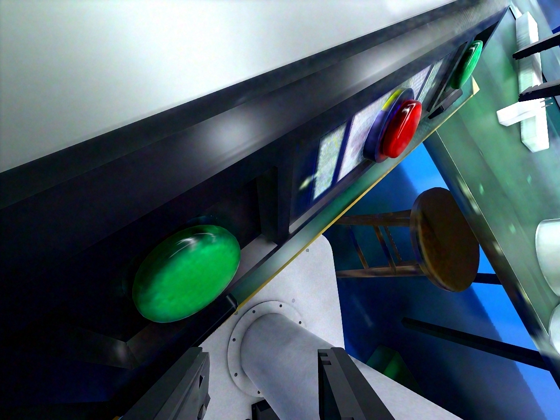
nearer item, the red button at (397, 140) vs the brown wooden stool at (446, 247): red button
point (339, 320) → the green button at (180, 286) length (centimetres): 82.9
depth reading for the green button at (180, 286) (centimetres): 7.7
point (234, 351) camera depth (centimetres): 61.6
spatial distance point (422, 368) to the brown wooden stool at (446, 247) (centimetres): 112.0
point (354, 296) z distance from camera (centimetres): 122.4
point (339, 320) camera range (centimetres): 78.5
far object point (275, 271) vs point (83, 116): point (275, 271)
